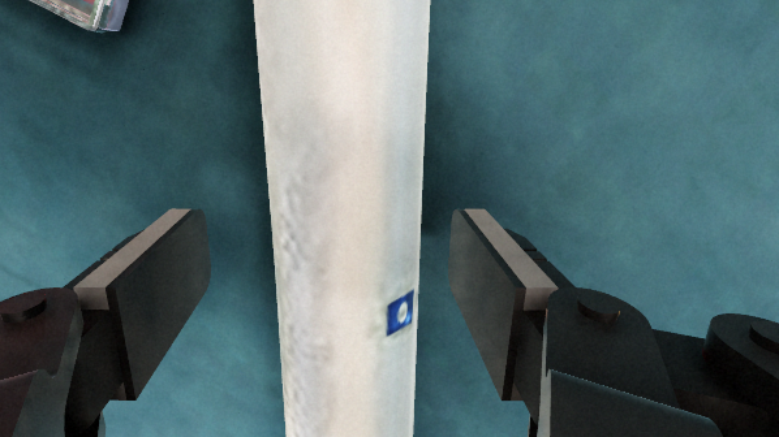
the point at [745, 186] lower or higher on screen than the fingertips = higher
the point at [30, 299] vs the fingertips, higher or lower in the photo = lower
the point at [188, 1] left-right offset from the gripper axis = left: 3.7 cm
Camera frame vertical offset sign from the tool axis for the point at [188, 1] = up
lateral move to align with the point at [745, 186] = right: 11.9 cm
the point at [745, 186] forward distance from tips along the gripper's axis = 1.7 cm
